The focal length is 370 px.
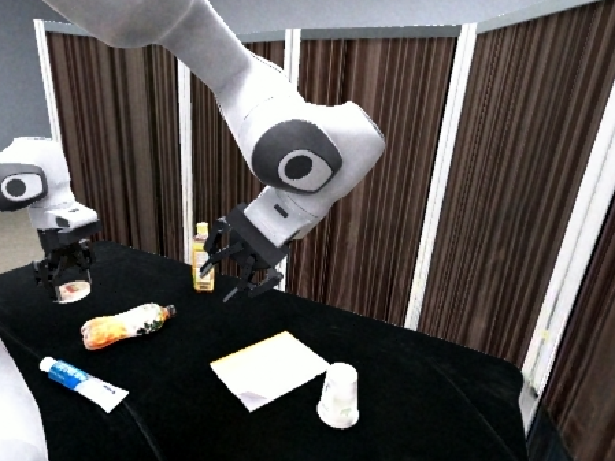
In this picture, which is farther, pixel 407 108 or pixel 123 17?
pixel 407 108

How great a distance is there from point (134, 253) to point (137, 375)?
0.654m

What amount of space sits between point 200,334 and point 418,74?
98.7cm

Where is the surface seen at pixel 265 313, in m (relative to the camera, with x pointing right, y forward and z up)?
(-0.120, 0.978, -0.224)

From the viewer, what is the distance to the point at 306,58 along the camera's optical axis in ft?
3.970

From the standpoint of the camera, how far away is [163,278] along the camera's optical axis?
43.82 inches

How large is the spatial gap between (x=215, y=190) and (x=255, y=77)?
1.154 m

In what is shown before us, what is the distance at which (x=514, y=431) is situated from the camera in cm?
70.1

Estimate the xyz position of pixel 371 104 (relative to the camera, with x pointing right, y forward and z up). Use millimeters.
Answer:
(199, 1219, 408)

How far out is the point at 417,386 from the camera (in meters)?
0.781

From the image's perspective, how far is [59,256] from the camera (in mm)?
720

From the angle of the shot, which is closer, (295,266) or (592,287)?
(592,287)

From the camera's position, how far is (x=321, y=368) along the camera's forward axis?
0.792 metres

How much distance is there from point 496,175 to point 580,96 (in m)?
0.261

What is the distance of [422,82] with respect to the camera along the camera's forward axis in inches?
46.17

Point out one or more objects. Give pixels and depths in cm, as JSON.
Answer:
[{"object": "drink bottle", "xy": [115, 330], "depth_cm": 77.6}]

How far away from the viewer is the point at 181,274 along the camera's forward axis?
114.9 centimetres

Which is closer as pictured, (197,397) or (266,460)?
(266,460)
